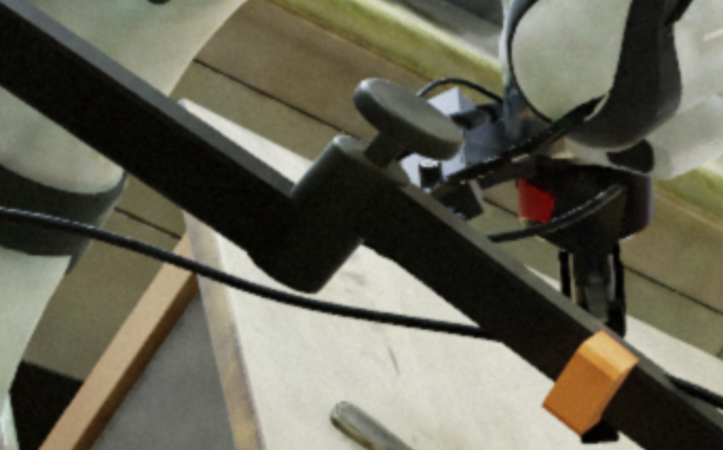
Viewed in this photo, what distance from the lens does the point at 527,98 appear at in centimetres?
171.3

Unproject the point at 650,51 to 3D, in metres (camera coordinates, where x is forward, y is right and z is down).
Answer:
(1.667, 0.140, -0.084)

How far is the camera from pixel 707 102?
182.9 cm

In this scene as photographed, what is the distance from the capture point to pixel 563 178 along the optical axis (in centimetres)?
184.9

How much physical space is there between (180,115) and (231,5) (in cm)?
33.1

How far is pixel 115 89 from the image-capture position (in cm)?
113.4

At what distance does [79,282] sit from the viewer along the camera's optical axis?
2.701m

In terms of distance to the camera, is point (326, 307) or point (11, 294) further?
point (11, 294)

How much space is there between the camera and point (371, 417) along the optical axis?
1922 mm

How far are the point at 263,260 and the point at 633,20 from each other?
0.552 meters

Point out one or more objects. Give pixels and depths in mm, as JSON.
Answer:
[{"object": "silver knife", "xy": [345, 419], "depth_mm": 1908}]

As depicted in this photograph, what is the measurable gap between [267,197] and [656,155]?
681 millimetres

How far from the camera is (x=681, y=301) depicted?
279.9 centimetres

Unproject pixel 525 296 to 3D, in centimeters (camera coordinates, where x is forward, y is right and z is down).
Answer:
(112.1, 5.3, 2.3)

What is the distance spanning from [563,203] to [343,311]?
2.289 ft

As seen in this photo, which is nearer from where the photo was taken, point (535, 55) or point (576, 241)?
point (535, 55)

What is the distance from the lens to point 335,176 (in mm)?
1132

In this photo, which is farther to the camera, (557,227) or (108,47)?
(557,227)
